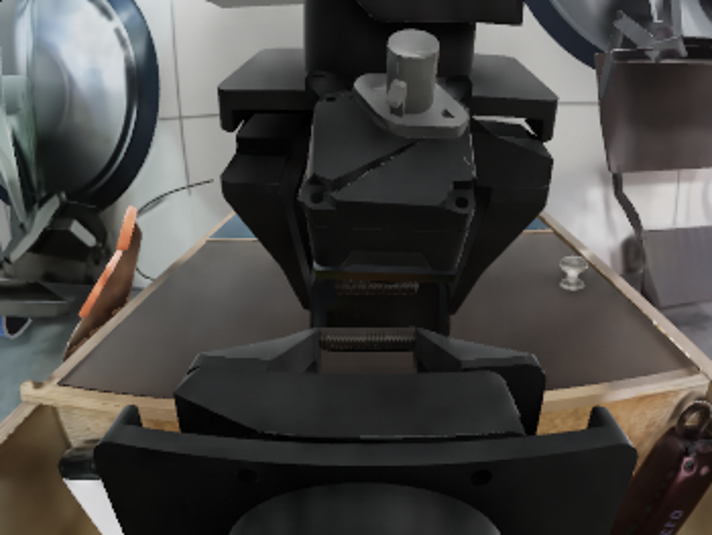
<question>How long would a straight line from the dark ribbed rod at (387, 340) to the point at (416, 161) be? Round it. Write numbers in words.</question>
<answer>Twelve centimetres</answer>
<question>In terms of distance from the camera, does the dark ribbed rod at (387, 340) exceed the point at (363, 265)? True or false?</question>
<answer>True</answer>
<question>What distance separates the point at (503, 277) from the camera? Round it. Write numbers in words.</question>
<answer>Forty centimetres</answer>
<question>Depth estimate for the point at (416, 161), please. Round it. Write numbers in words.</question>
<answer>Seven centimetres</answer>
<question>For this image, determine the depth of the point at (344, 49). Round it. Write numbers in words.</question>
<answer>Thirteen centimetres</answer>
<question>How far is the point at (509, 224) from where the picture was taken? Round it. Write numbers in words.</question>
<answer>Sixteen centimetres</answer>
